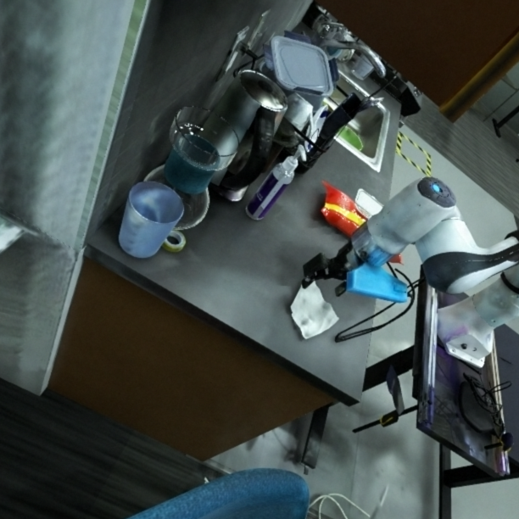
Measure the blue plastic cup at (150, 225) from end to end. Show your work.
Physical size ≈ 13.7 cm
Opposite edges: (142, 257), (161, 183)
Apparent size = sqrt((161 - 142)^2 + (257 - 183)^2) = 76 px
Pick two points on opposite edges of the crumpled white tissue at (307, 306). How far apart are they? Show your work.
Physical size ≈ 10.1 cm
Opposite edges: (298, 291), (322, 331)
Apparent size = sqrt((322 - 298)^2 + (331 - 291)^2) = 47 px
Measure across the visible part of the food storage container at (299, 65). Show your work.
Physical size ≈ 20.7 cm
Opposite edges: (269, 42), (333, 91)
Apparent size = sqrt((333 - 269)^2 + (91 - 42)^2) = 81 px
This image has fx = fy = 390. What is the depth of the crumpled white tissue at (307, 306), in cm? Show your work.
Distance from the camera = focal length * physical size / apparent size = 390 * 10.1 / 47 = 83.8 cm
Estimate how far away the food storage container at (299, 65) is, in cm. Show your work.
Distance from the camera = focal length * physical size / apparent size = 390 * 20.7 / 81 = 99.7 cm
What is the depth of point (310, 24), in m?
1.77
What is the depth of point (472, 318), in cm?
110.5
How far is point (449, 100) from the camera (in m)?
0.37
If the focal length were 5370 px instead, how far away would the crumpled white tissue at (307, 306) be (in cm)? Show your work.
Distance from the camera = focal length * physical size / apparent size = 5370 * 10.1 / 47 = 1154.0 cm
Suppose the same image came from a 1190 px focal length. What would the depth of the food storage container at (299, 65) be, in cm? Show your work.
Distance from the camera = focal length * physical size / apparent size = 1190 * 20.7 / 81 = 304.1 cm
